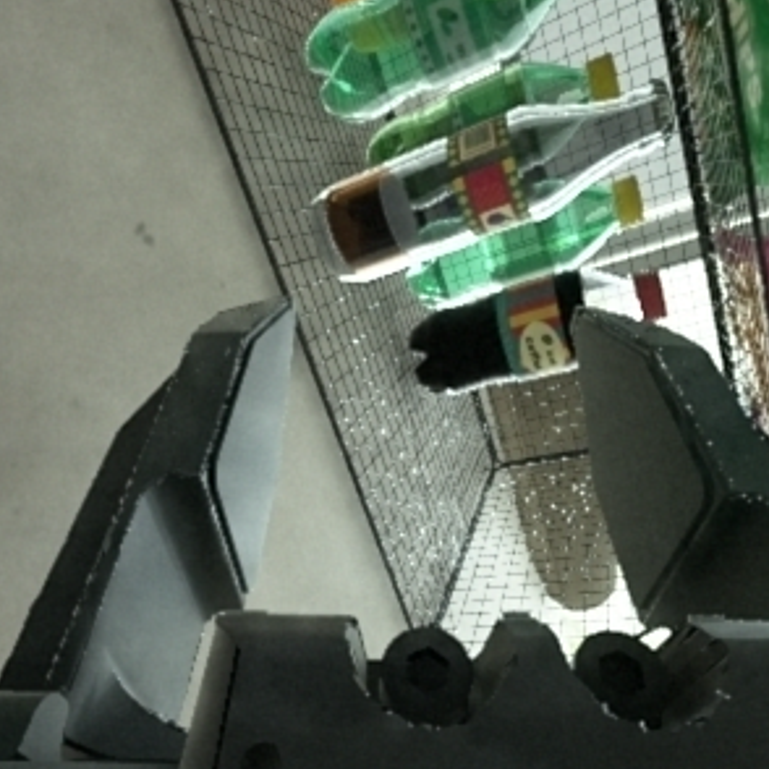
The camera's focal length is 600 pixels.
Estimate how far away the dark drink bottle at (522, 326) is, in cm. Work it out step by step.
Real size ≈ 6.2 cm
Edges: (512, 285), (536, 378)
Size in pixels = √((536 − 512)² + (378 − 285)²) = 96 px
Distance from the camera = focal length × real size ÷ size in pixels = 600 × 6.2 ÷ 96 = 38.8 cm
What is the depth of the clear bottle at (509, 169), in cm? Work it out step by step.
Real size ≈ 17.2 cm
Edges: (316, 247), (659, 110)
Size in pixels = √((659 − 316)² + (247 − 110)²) = 369 px
Distance from the camera = focal length × real size ÷ size in pixels = 600 × 17.2 ÷ 369 = 28.0 cm
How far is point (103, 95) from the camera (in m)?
0.21
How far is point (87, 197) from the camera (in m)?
0.19
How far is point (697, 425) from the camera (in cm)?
6.7
